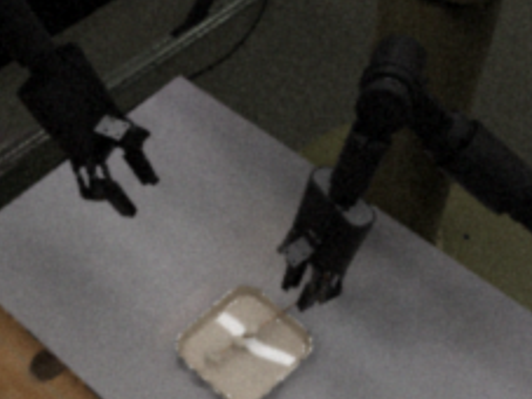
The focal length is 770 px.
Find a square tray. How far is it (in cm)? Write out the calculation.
Pixel: (214, 332)
Edges: (206, 381), (279, 307)
Size in pixels = sqrt((279 - 206)**2 + (381 - 307)**2) = 104 px
Actual size ~ 14.8 cm
Distance = focal length * actual size / size in pixels = 770 * 14.8 / 104 = 109.6 cm
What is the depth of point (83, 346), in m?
1.07
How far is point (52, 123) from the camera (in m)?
0.87
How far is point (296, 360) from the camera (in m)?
1.06
